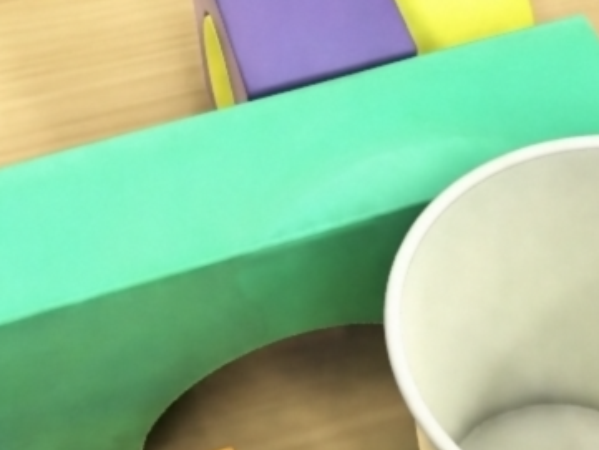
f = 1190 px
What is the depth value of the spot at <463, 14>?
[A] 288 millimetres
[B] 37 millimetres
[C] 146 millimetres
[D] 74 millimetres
[A] 288 millimetres

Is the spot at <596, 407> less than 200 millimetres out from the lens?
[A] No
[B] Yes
[A] No

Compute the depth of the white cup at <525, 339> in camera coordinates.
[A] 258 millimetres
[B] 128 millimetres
[A] 258 millimetres

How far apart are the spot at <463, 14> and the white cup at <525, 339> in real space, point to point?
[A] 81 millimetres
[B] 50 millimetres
[A] 81 millimetres

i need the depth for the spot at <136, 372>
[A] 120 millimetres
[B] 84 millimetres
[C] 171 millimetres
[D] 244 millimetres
[D] 244 millimetres

